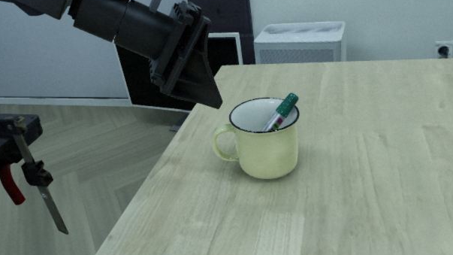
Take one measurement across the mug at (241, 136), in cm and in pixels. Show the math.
Real span ≈ 11.8 cm
Edges: (211, 135), (297, 139)
Span in the image = √((297 - 211)² + (139 - 135)²) = 86 px
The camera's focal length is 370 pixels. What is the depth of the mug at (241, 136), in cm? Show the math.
Distance from the camera = focal length · real span / span in the image = 370 · 11.8 / 86 = 50.8 cm
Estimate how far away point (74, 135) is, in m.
2.219
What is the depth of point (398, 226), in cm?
41.0
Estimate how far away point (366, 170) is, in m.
0.499
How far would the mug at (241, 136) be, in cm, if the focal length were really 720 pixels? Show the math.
Distance from the camera = focal length · real span / span in the image = 720 · 11.8 / 86 = 98.8 cm
